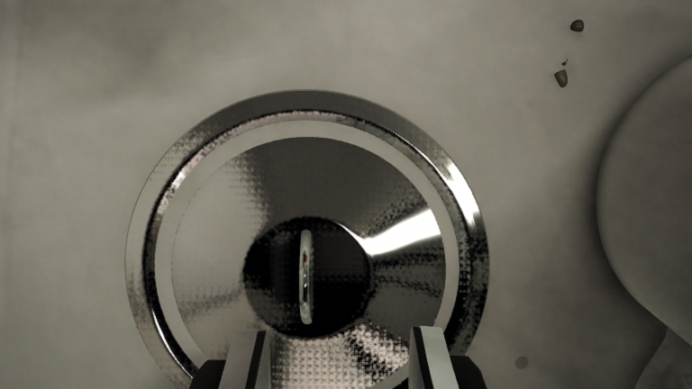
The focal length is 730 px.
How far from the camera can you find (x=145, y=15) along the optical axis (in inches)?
7.28

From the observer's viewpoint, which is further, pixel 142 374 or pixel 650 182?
pixel 142 374

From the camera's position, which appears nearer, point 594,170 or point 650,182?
point 650,182

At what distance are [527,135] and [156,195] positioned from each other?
9.9 centimetres

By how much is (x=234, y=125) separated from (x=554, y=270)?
0.09 m

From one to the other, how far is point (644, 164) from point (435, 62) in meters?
0.06

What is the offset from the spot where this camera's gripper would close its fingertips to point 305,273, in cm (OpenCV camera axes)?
(-0.9, -1.6, 2.0)

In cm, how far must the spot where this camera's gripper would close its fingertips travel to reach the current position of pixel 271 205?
4.8

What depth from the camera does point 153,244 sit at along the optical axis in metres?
0.20

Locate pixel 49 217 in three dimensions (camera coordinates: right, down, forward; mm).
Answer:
(-79, 6, 195)

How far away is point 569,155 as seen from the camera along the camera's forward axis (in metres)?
0.19

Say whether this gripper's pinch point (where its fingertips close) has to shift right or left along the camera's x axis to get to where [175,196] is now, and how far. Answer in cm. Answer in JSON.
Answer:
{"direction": "left", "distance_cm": 4.4}

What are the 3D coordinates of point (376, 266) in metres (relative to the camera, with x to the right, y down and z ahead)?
(0.008, 0.019, 0.193)

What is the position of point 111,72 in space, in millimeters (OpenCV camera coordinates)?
(-60, -31, 188)

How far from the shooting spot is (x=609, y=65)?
0.616 ft

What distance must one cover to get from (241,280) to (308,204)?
1.07 inches

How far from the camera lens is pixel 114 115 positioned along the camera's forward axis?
0.19 meters

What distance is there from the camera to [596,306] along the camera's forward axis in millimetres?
200

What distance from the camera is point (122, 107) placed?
189mm

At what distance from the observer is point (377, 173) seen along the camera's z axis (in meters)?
0.19

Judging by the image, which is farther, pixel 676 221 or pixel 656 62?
pixel 656 62

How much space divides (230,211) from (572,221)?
91 mm

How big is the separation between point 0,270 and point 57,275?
0.050 feet

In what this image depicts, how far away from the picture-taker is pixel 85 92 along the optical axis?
7.43 inches
